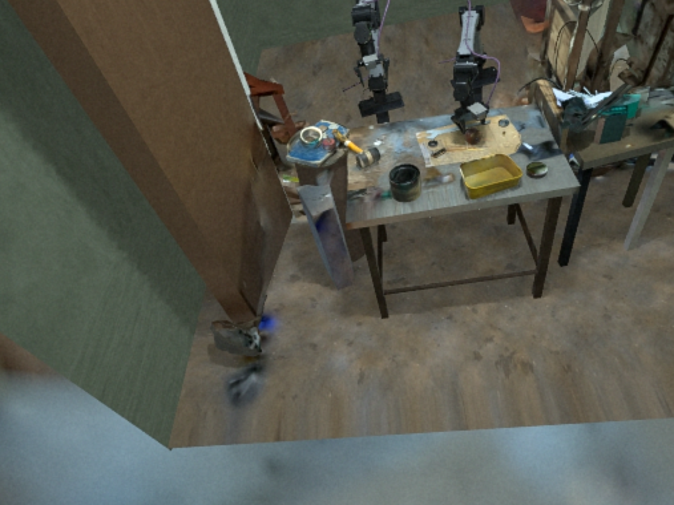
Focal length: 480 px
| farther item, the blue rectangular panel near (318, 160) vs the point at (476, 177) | blue rectangular panel near (318, 160) |
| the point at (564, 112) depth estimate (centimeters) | 180 |
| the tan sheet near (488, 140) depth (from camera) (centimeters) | 197 |
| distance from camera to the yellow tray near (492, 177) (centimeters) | 182 |
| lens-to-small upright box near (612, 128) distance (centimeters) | 182 |
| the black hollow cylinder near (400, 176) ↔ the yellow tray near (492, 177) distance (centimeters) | 35 |
